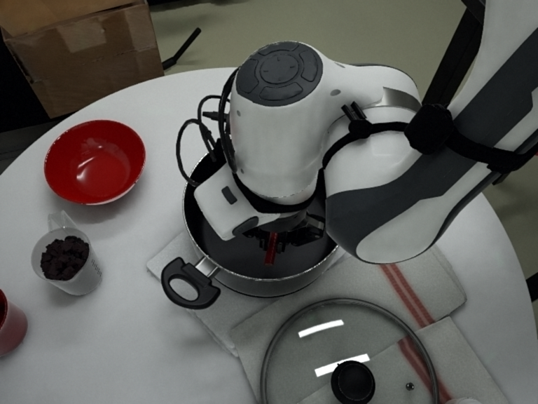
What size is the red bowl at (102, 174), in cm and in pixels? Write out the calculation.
True span ≈ 15.8 cm
Edge pixels: (44, 162), (145, 162)
Span in the image = 145 - 44 = 101 px
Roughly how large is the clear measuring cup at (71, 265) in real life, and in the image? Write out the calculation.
True span ≈ 10.8 cm
Edge pixels: (44, 235), (92, 289)
Span in the image = √((92 - 44)² + (289 - 235)²) = 72 px
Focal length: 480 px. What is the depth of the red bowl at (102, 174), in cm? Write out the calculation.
Distance = focal length × true span / span in the image = 480 × 15.8 / 101 = 75.1 cm
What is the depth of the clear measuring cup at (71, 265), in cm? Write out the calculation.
Distance = focal length × true span / span in the image = 480 × 10.8 / 72 = 72.0 cm
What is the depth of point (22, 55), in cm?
95.8
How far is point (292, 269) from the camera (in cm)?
74.0
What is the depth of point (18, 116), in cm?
152.7
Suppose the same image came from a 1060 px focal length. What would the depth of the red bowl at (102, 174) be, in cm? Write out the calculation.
Distance = focal length × true span / span in the image = 1060 × 15.8 / 101 = 165.8 cm
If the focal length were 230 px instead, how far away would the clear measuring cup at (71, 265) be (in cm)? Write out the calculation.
Distance = focal length × true span / span in the image = 230 × 10.8 / 72 = 34.5 cm
